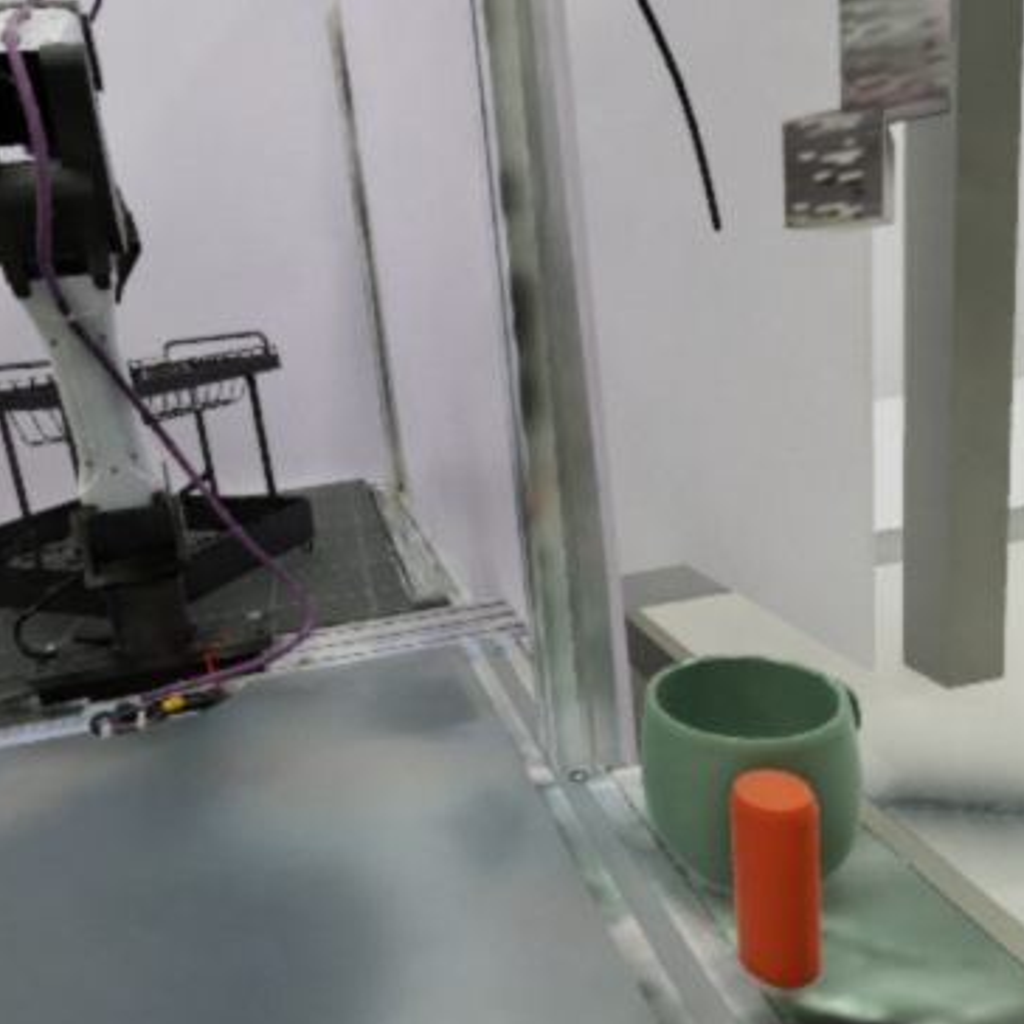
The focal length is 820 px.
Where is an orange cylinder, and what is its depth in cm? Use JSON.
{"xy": [769, 921], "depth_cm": 31.1}
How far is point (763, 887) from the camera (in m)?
0.31
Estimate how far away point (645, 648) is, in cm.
66.0
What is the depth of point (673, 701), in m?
0.42
